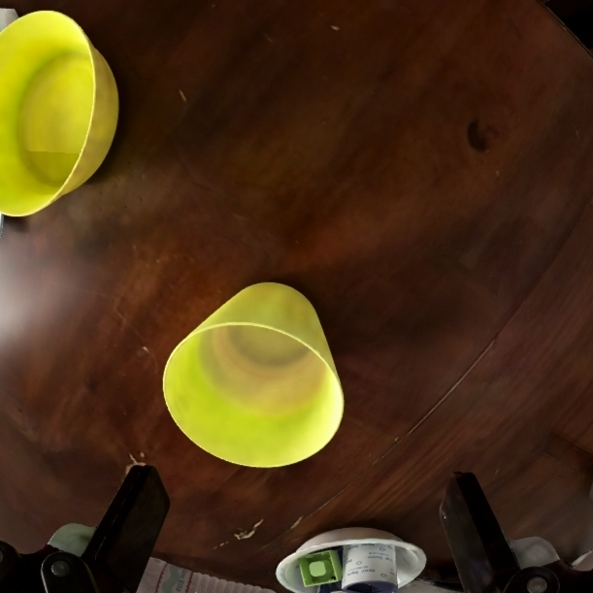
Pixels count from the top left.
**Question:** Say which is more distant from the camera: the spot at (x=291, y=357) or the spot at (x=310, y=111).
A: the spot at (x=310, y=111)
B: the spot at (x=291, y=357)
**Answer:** B

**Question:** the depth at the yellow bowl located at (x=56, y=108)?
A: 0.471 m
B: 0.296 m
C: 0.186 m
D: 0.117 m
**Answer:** C

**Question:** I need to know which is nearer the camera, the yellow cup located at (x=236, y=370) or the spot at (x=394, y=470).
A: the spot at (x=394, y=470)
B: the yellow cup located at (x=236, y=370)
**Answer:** B

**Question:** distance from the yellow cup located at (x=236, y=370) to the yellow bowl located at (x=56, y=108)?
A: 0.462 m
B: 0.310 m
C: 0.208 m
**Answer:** C

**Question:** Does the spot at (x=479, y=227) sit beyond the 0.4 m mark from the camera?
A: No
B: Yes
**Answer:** A

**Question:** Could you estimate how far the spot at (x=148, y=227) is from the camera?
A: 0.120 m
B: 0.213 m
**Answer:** B

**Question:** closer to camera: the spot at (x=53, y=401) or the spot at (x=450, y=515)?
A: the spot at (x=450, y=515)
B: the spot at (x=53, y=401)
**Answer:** A

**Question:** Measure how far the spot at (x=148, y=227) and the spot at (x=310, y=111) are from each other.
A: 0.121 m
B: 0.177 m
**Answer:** A

